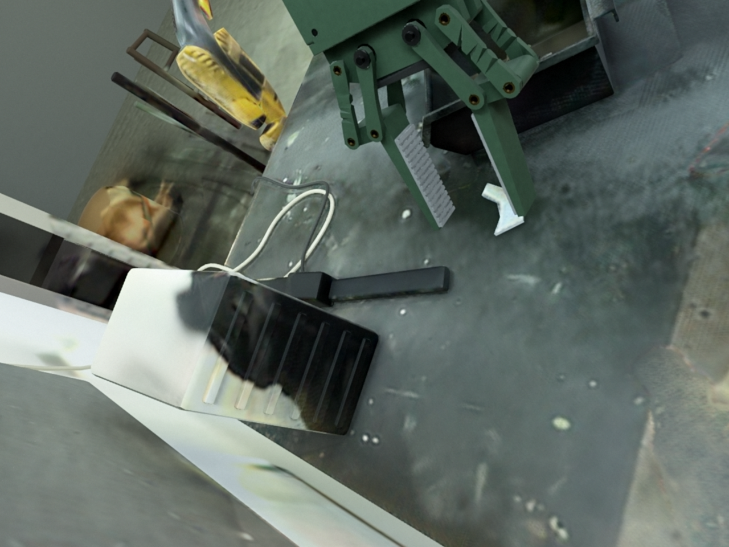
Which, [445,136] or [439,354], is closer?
[439,354]

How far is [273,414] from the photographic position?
0.40 m

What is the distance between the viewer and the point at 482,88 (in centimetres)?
27.9

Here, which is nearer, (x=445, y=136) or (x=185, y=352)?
(x=185, y=352)

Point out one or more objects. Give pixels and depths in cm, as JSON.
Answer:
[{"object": "yellow drill", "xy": [246, 84], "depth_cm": 68.3}, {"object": "long black bar", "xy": [312, 287], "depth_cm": 51.8}, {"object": "rectangular box", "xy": [307, 362], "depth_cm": 41.6}]

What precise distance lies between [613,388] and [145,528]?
289 millimetres

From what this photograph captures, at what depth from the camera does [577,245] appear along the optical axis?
40.0cm

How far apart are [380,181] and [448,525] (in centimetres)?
32.7

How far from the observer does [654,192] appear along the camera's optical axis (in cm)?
37.9

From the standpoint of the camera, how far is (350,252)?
54.5cm

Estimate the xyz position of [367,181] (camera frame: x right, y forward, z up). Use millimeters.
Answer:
(3, 568, 98)

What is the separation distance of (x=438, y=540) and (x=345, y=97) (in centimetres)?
31.1

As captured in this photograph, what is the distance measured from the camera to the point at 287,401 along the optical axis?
1.335 feet

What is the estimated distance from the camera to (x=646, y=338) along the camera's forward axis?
349 millimetres

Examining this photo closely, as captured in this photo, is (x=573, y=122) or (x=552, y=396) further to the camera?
(x=573, y=122)

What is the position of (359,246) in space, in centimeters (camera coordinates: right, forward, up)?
(-0.5, 54.1, 2.7)

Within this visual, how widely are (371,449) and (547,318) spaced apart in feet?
0.59

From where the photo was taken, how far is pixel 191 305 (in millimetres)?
368
